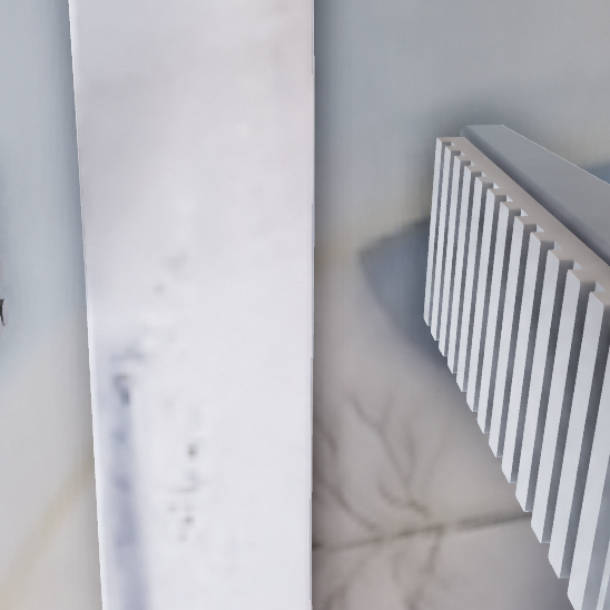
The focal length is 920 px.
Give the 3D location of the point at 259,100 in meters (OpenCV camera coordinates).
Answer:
(-0.005, -0.022, 0.102)

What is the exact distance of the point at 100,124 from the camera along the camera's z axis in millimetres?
101

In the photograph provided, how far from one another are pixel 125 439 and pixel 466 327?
0.141 ft

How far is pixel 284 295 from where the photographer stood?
0.106m

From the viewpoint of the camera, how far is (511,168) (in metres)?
0.088

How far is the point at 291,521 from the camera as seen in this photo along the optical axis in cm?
11.1

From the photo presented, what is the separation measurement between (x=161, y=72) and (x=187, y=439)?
0.042 metres

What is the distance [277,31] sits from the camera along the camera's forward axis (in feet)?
0.330

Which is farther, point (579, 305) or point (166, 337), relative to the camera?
point (166, 337)

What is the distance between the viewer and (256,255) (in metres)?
0.105

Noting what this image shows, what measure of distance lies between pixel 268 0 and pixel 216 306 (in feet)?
0.111

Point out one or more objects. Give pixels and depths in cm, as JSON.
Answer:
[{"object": "long white box", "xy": [200, 140], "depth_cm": 10.2}]

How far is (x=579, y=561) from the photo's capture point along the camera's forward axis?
64 millimetres

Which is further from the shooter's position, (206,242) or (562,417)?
(206,242)

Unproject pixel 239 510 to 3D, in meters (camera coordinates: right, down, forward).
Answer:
(-0.008, 0.025, 0.111)

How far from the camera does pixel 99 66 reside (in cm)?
10.0

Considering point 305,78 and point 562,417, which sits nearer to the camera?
point 562,417
